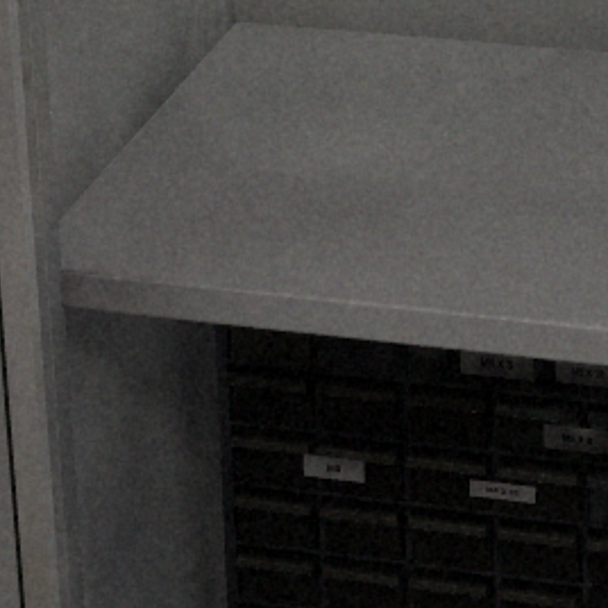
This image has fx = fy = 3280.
> what depth is point [193, 277] at
Answer in m. Number only.
1.85
> From where this photo was taken, how far away is point [545, 545]? Answer in m. Number only.
2.12
> How far does point [132, 450] lie from the point of view of this shot? Answer in m. Number only.
2.10
> Work out how far point [100, 463] is from point [132, 450]. Answer in m. Number only.
0.06
> How far back from the lens is point [53, 103]? Answer in m. Number only.
1.90
> From the camera, how far is point [400, 532]? Answer in m. Number only.
2.15
> Work out how far point [100, 463] is from the camera's viewpoint. Answer in m. Number only.
2.04
